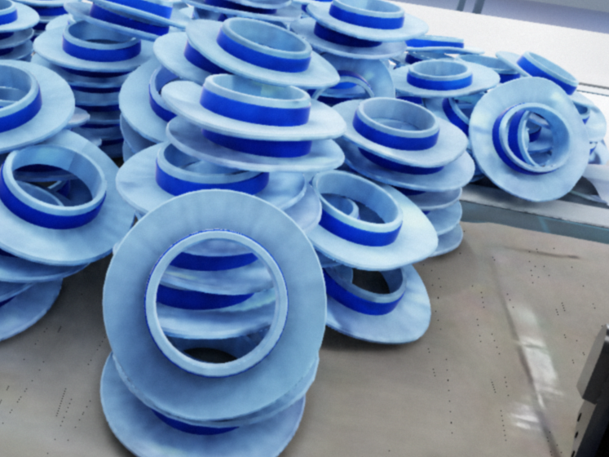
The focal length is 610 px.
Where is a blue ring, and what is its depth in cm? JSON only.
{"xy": [255, 225], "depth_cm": 37.7}
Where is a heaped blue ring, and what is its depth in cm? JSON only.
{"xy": [240, 108], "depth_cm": 41.1}
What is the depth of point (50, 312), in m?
0.453
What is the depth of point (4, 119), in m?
0.470
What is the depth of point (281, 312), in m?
0.351
